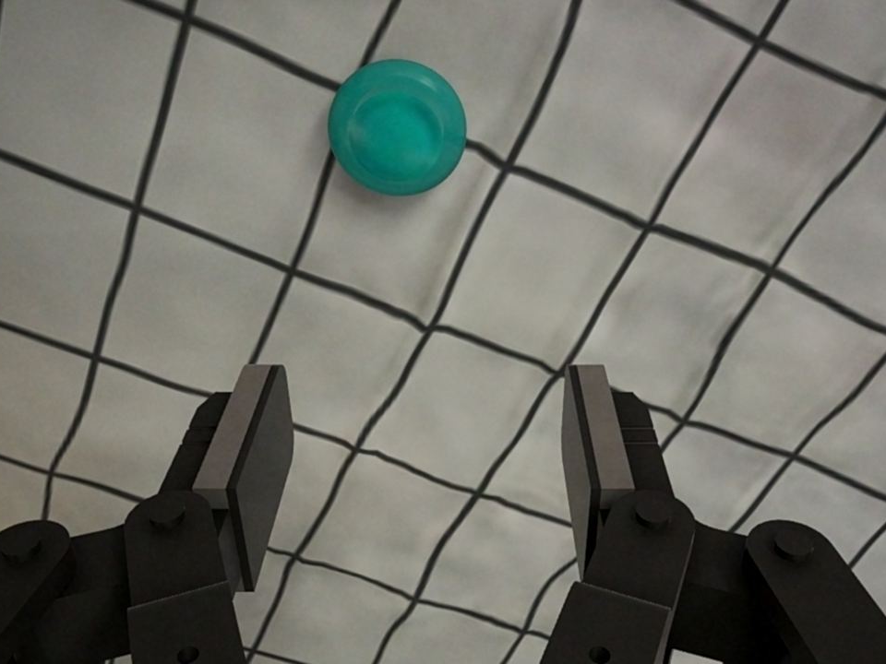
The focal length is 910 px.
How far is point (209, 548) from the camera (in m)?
0.12
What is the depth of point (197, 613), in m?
0.11
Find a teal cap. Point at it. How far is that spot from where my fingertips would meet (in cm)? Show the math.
Where the fingertips would meet: at (425, 414), depth ≈ 17.1 cm
Teal cap: at (391, 146), depth ≈ 19.8 cm
Forward = object depth - fingertip depth = 19.8 - 17.1 = 2.7 cm
Right of the fingertips ≈ -0.9 cm
Down from the fingertips ≈ -5.6 cm
Straight-line distance = √(forward² + right² + down²) = √(2.7² + (-0.9)² + (-5.6)²) = 6.3 cm
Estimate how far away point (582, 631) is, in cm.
10.6
